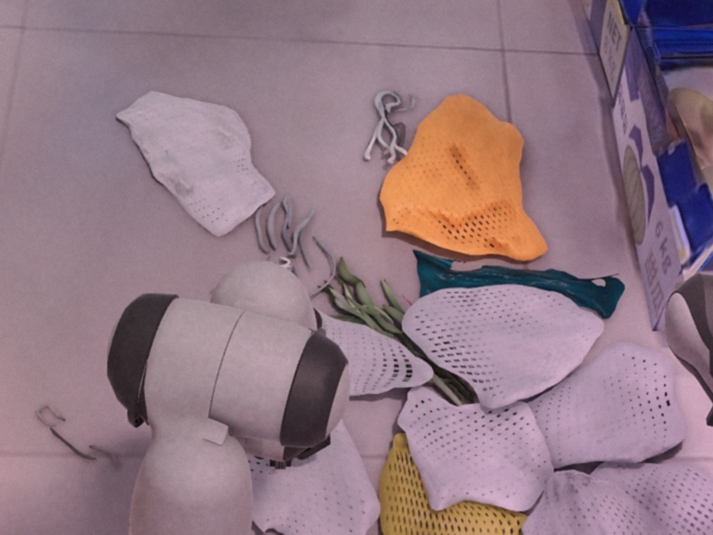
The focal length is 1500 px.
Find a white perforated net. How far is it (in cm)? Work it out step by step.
Position in the image: (456, 472)
Edges: (409, 447), (548, 449)
Apparent size = √((548 - 409)² + (449 - 447)²) = 139 px
Physical size ≈ 19.0 cm
Depth = focal length · physical size / apparent size = 1500 · 19.0 / 139 = 205.0 cm
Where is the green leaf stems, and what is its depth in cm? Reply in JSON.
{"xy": [369, 319], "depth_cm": 216.3}
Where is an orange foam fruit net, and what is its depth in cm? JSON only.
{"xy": [491, 170], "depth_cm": 234.4}
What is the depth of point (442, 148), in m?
2.352
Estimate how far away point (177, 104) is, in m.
2.362
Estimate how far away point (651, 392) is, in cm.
213.4
